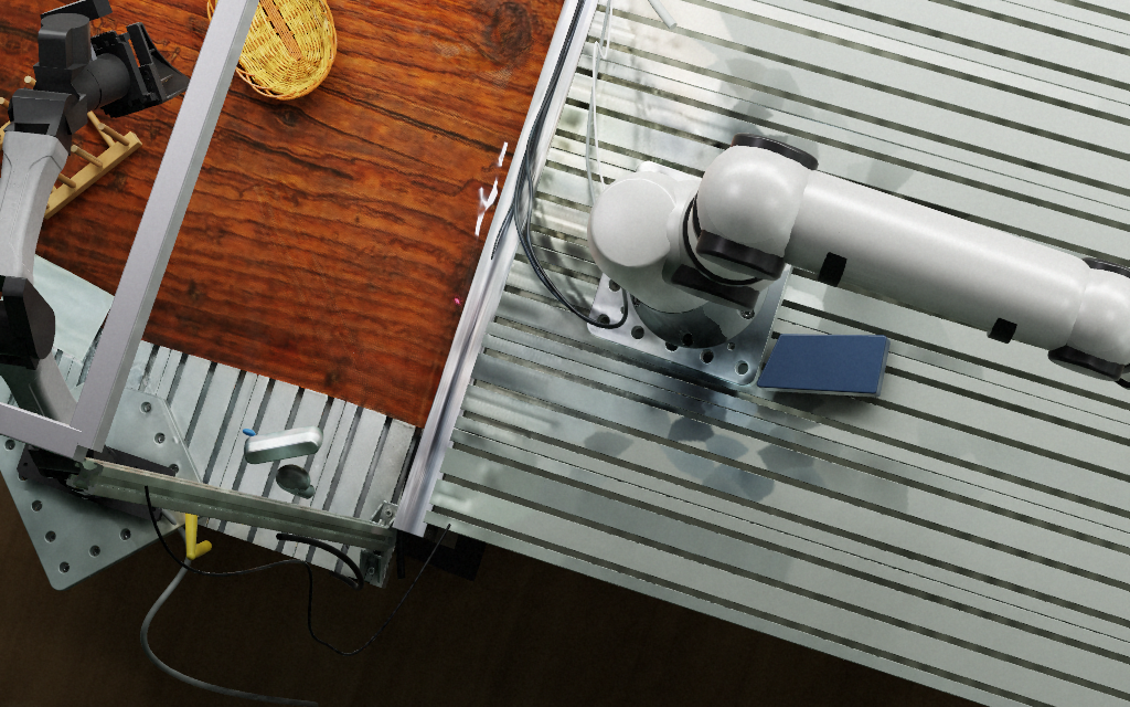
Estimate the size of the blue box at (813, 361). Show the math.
Physical size ≈ 13.9 cm
Edges: (768, 359), (885, 366)
Size in the image = √((885 − 768)² + (366 − 359)²) = 117 px
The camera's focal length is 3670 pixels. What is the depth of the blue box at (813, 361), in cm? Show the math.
Depth = focal length × physical size ÷ size in the image = 3670 × 13.9 ÷ 117 = 436.0 cm
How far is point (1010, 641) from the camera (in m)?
4.246
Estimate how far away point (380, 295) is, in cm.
455.2
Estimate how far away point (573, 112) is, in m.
4.454
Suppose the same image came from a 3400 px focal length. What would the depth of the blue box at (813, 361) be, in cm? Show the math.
Depth = focal length × physical size ÷ size in the image = 3400 × 13.9 ÷ 117 = 403.9 cm
